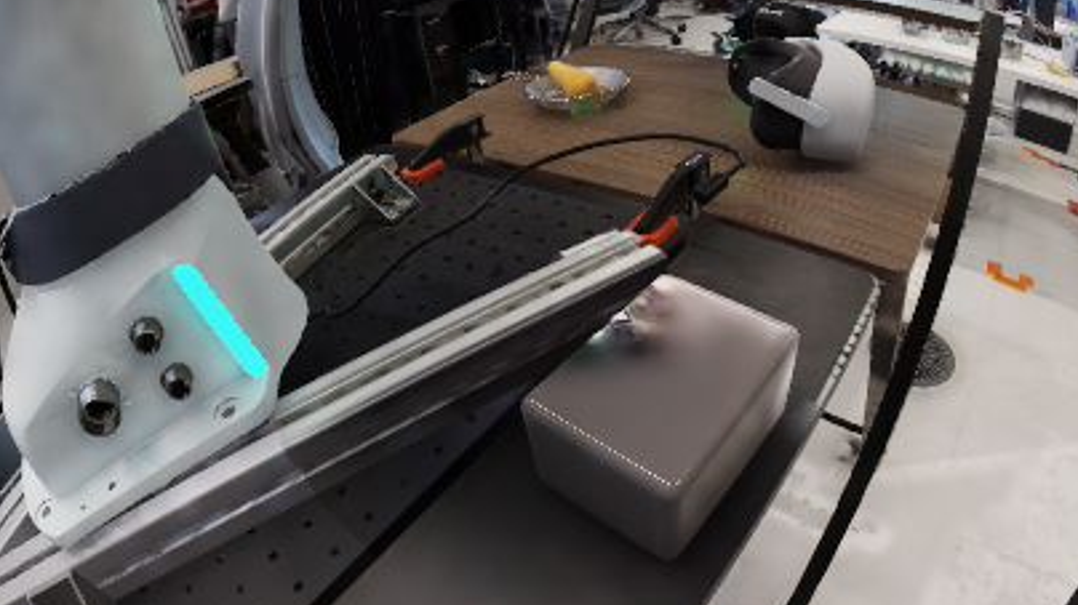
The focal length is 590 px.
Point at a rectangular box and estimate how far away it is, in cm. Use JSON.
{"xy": [612, 409], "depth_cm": 23.8}
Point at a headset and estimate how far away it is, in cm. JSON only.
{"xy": [812, 94], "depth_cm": 46.2}
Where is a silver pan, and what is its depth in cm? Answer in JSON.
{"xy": [617, 78], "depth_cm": 72.0}
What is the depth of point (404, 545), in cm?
26.8
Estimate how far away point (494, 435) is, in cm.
31.1
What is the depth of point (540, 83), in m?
0.73
